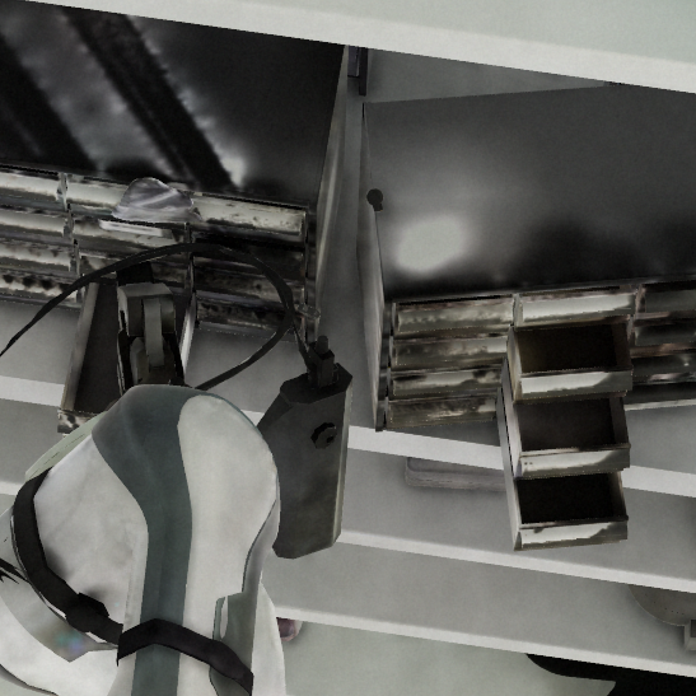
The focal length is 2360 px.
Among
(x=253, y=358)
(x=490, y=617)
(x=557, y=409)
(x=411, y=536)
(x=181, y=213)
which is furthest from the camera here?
(x=490, y=617)

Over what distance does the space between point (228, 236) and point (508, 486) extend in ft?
0.78

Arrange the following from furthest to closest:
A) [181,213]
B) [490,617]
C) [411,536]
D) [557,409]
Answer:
1. [490,617]
2. [411,536]
3. [557,409]
4. [181,213]

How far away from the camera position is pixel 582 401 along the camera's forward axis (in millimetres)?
1444

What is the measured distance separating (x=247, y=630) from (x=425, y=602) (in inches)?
33.00

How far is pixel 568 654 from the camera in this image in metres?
1.91

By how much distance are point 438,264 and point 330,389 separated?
105 millimetres

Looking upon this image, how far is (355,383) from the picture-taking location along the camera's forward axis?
1.51 metres

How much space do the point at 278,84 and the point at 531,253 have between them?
0.18 m

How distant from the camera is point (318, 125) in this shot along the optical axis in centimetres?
136.3

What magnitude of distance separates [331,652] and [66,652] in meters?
1.01

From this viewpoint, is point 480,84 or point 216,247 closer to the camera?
point 216,247

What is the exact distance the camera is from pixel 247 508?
1.12 m

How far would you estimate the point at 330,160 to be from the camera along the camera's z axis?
1403 mm

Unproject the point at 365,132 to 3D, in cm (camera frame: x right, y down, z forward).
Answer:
(1.0, -12.4, 136.4)

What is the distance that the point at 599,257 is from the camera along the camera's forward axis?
4.370ft

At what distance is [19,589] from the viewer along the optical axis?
1148 millimetres

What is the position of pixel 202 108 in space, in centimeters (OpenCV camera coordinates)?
(-8.4, -13.8, 136.6)

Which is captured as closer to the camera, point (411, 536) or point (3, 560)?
point (3, 560)

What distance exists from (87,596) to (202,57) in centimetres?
38.3

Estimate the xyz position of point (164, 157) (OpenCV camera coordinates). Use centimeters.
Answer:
(-10.5, -10.9, 135.2)

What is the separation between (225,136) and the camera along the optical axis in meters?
1.36
